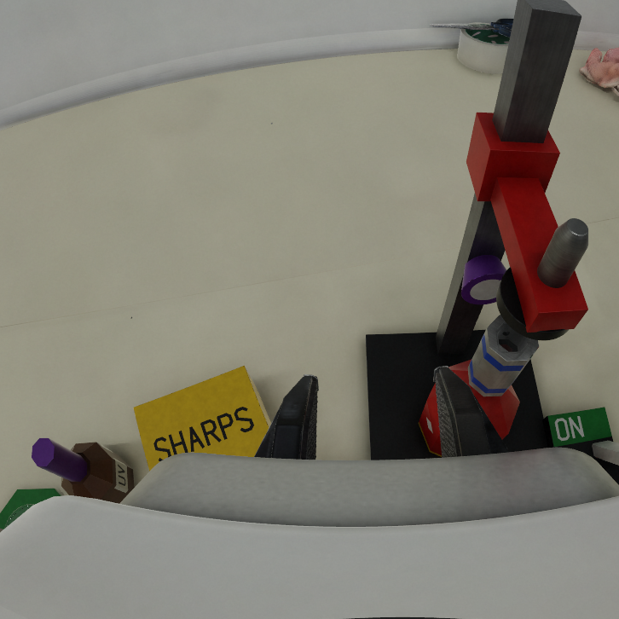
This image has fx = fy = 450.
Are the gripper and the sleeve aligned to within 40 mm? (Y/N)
N
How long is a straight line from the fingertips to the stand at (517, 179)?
approx. 106 mm
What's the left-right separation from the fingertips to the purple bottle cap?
191 mm left
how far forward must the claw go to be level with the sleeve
approx. 49 mm
